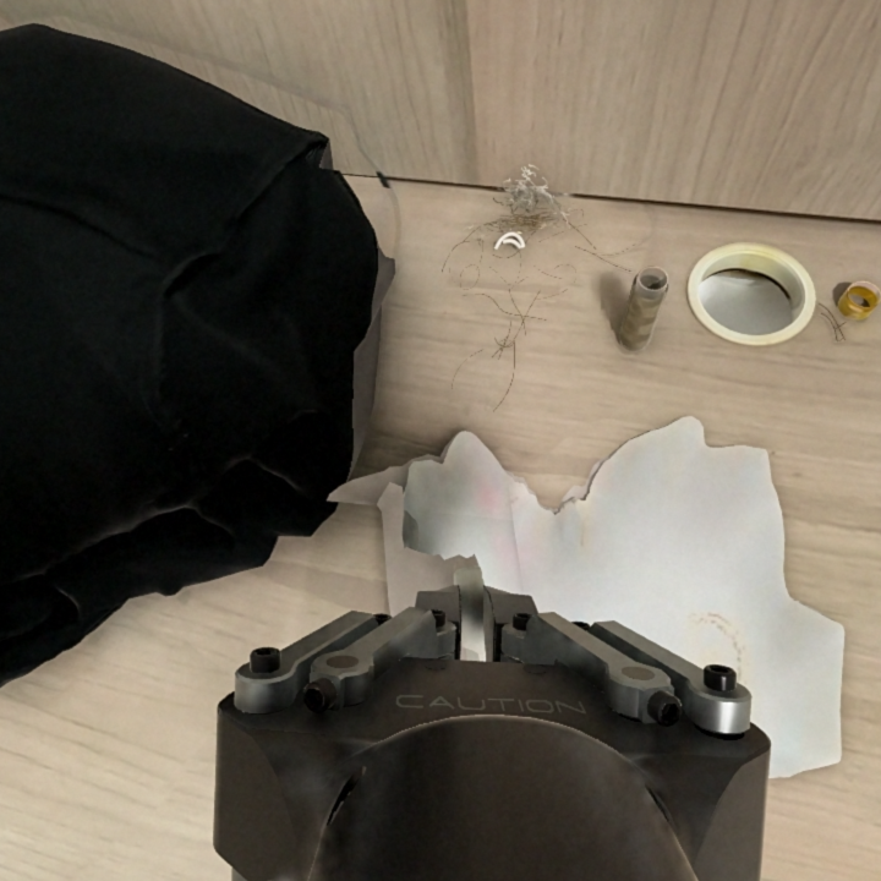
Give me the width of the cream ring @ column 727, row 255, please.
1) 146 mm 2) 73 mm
2) 73 mm
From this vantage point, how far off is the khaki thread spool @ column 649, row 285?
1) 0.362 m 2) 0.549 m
1) 0.362 m
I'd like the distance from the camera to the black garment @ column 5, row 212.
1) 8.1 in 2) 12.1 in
2) 12.1 in
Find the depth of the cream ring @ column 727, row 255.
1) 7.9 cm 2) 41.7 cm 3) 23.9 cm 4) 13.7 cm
2) 41.7 cm
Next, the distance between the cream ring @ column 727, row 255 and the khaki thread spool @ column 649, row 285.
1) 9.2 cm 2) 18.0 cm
1) 9.2 cm
